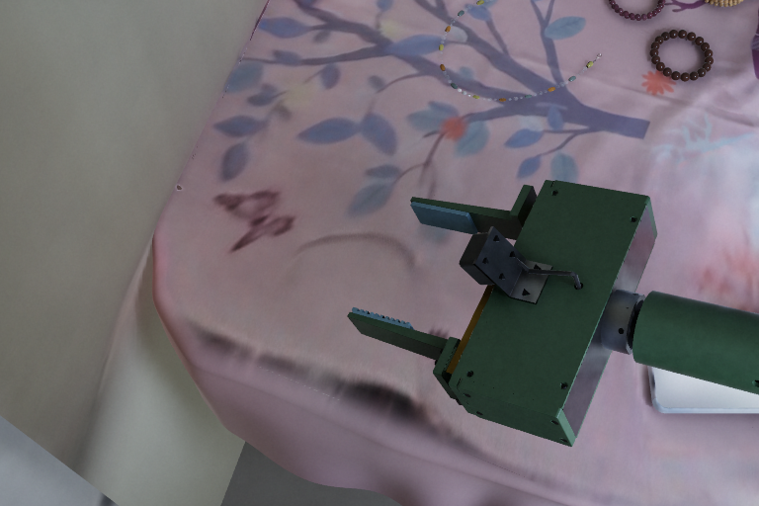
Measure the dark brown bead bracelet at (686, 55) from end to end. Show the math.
True span ≈ 6.1 cm
Edge pixels: (650, 55), (712, 55)
Span in pixels = 712 - 650 = 62 px
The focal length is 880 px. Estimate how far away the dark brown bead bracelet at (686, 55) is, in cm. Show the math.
Depth = focal length × true span / span in pixels = 880 × 6.1 / 62 = 86.6 cm
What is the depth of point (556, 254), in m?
0.538
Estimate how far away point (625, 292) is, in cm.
51.9
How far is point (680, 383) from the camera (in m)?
0.707
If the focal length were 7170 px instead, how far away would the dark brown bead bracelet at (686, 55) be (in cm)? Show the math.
Depth = focal length × true span / span in pixels = 7170 × 6.1 / 62 = 705.4 cm
